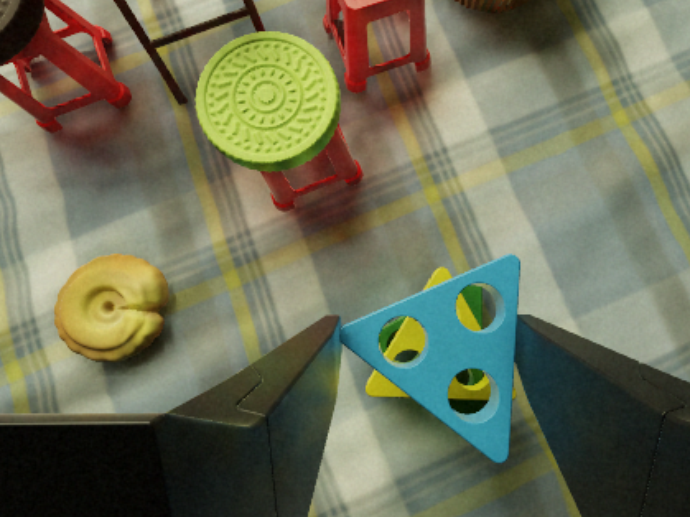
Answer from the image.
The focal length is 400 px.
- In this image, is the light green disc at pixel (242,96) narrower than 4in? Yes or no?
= Yes.
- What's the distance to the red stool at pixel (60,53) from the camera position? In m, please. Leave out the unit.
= 0.142
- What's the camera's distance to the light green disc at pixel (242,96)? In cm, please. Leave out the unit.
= 12.1
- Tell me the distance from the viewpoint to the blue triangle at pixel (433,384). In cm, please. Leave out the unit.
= 10.0
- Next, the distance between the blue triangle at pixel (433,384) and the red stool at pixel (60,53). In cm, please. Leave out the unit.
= 17.0
